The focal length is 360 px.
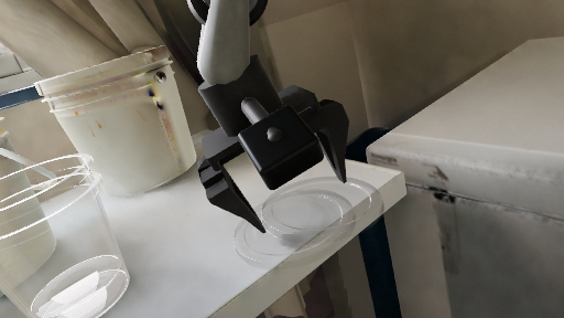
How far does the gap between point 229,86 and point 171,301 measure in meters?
0.190

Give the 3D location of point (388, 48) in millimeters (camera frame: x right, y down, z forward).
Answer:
(324, -337, 1095)

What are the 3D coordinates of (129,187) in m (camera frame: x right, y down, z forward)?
(-0.235, 0.043, 0.553)

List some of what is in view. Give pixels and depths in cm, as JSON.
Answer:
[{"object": "clear plastic cup", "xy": [26, 189], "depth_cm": 34.5}, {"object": "clear plastic lid", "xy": [293, 208], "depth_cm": 36.7}]

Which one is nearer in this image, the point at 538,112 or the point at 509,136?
the point at 509,136

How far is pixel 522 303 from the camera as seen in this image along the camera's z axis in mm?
420

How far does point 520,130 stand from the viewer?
16.37 inches

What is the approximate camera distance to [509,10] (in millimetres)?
817

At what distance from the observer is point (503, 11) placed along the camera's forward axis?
82.6 centimetres

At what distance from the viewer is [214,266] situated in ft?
1.113

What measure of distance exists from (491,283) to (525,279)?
4.4cm

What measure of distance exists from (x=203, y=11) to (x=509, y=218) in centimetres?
36.8

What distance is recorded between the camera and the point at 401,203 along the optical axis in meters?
0.499

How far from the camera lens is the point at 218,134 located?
0.323m

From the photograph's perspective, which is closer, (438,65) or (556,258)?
(556,258)

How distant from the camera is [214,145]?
0.992 ft

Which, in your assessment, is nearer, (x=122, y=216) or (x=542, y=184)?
(x=542, y=184)

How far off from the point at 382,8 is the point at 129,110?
32.78 inches
